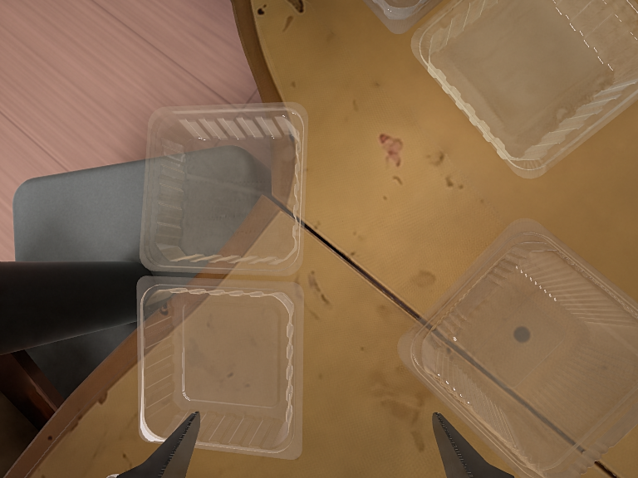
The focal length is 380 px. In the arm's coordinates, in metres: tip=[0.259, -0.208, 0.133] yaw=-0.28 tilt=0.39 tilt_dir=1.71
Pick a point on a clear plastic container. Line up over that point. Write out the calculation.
Clear plastic container: at (241, 372)
Where the gripper would land: (341, 350)
Offset right in the image: about -0.065 m
Offset up in the image: about -0.016 m
Image right, in the arm's axes = (cos(yaw), sin(yaw)) = (cos(-0.28), sin(-0.28)) = (0.961, -0.276)
Image up, in the arm's axes = (-sin(yaw), cos(yaw)) = (0.276, 0.961)
Move = offset right * image right + offset up * image up = -0.065 * (0.961, -0.276) + (-0.016) * (0.276, 0.961) = (-0.067, 0.003) m
Goal = tip + move = (0.259, -0.208) + (-0.067, 0.003) = (0.192, -0.205) m
Length of the move = sqrt((-0.067)^2 + 0.003^2) = 0.067 m
Lined up before the move (within 0.02 m)? 0.067 >= 0.02, so no
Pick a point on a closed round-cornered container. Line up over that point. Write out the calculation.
Closed round-cornered container: at (501, 324)
Where the gripper would land: (341, 350)
Offset right in the image: about 0.081 m
Offset up in the image: about 0.027 m
Image right, in the arm's axes = (cos(yaw), sin(yaw)) = (cos(-0.28), sin(-0.28)) = (0.961, -0.276)
Image up, in the arm's axes = (-sin(yaw), cos(yaw)) = (0.276, 0.961)
Move = offset right * image right + offset up * image up = 0.081 * (0.961, -0.276) + 0.027 * (0.276, 0.961) = (0.085, 0.004) m
Goal = tip + move = (0.259, -0.208) + (0.085, 0.004) = (0.344, -0.204) m
Length of the move = sqrt(0.085^2 + 0.004^2) = 0.085 m
Lined up before the move (within 0.02 m)? 0.085 >= 0.02, so no
